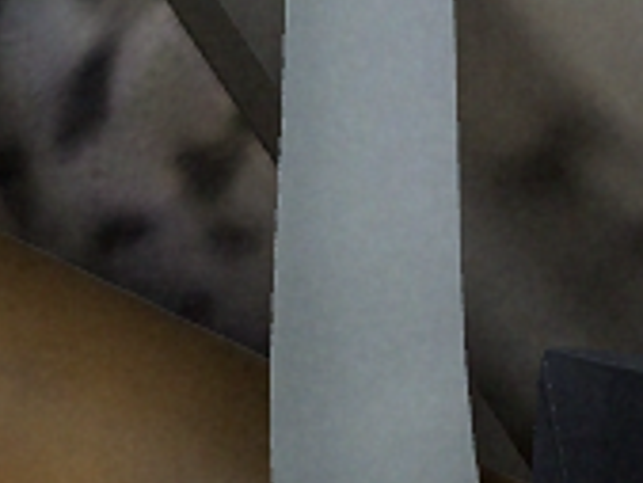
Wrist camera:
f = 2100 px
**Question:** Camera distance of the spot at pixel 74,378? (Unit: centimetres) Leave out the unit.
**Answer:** 15.0

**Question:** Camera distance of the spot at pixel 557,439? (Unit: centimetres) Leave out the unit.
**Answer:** 11.4

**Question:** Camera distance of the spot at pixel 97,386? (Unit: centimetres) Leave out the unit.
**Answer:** 15.0

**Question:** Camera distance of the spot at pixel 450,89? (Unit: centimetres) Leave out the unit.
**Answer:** 14.9

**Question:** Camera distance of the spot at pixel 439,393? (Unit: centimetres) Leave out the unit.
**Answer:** 14.5

